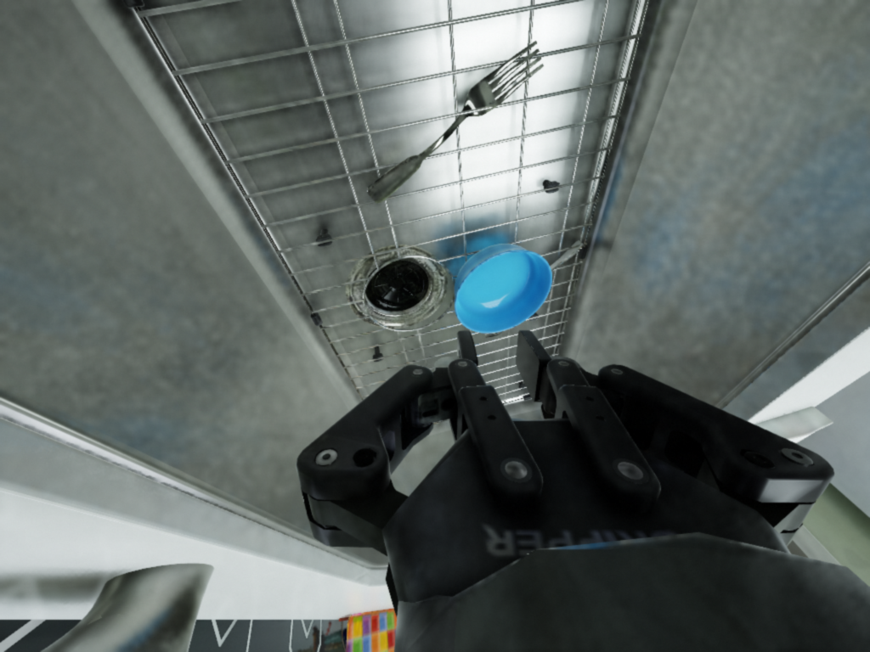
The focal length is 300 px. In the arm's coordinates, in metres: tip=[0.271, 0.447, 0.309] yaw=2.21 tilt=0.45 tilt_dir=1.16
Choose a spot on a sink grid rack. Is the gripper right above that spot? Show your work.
Sink grid rack: at (550, 185)
Spot straight below the gripper: (420, 202)
Gap right in the image ≈ 0.133 m
Gap up in the image ≈ 0.012 m
Image right, in the arm's axes = (cos(yaw), sin(yaw)) = (cos(2.21), sin(2.21)) = (-0.597, 0.803)
Image up, in the arm's axes = (-sin(yaw), cos(yaw)) = (-0.803, -0.597)
Move = gap right * image right + gap up * image up = 0.133 * (-0.597, 0.803) + 0.012 * (-0.803, -0.597) = (-0.089, 0.100) m
New position = tip + move = (0.271, 0.447) + (-0.089, 0.100) = (0.182, 0.547) m
Distance to move = sqrt((-0.089)^2 + 0.100^2) = 0.134 m
Lined up (within 0.02 m)? 0.134 >= 0.02, so no
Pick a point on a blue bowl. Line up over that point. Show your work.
Blue bowl: at (496, 299)
Spot straight below the gripper: (420, 202)
Gap right in the image ≈ 0.089 m
Gap up in the image ≈ -0.126 m
Image right, in the arm's axes = (cos(yaw), sin(yaw)) = (cos(2.21), sin(2.21)) = (-0.597, 0.803)
Image up, in the arm's axes = (-sin(yaw), cos(yaw)) = (-0.803, -0.597)
Move = gap right * image right + gap up * image up = 0.089 * (-0.597, 0.803) + (-0.126) * (-0.803, -0.597) = (0.048, 0.147) m
New position = tip + move = (0.271, 0.447) + (0.048, 0.147) = (0.319, 0.594) m
Distance to move = sqrt(0.048^2 + 0.147^2) = 0.155 m
Lined up before the move (within 0.02 m)? 0.155 >= 0.02, so no
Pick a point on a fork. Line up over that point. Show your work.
Fork: at (473, 100)
Spot straight below the gripper: (420, 202)
Gap right in the image ≈ 0.044 m
Gap up in the image ≈ 0.087 m
Image right, in the arm's axes = (cos(yaw), sin(yaw)) = (cos(2.21), sin(2.21)) = (-0.597, 0.803)
Image up, in the arm's axes = (-sin(yaw), cos(yaw)) = (-0.803, -0.597)
Move = gap right * image right + gap up * image up = 0.044 * (-0.597, 0.803) + 0.087 * (-0.803, -0.597) = (-0.096, -0.017) m
New position = tip + move = (0.271, 0.447) + (-0.096, -0.017) = (0.175, 0.430) m
Distance to move = sqrt((-0.096)^2 + (-0.017)^2) = 0.097 m
Lined up before the move (within 0.02 m)? 0.097 >= 0.02, so no
